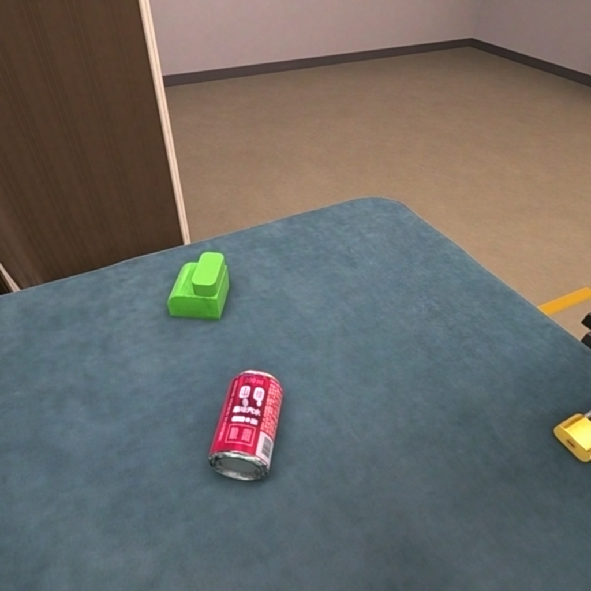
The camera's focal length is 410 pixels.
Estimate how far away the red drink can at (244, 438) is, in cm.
36.2
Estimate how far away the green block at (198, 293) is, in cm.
51.4
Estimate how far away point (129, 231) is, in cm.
131.1
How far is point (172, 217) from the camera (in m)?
1.376
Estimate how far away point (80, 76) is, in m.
0.989
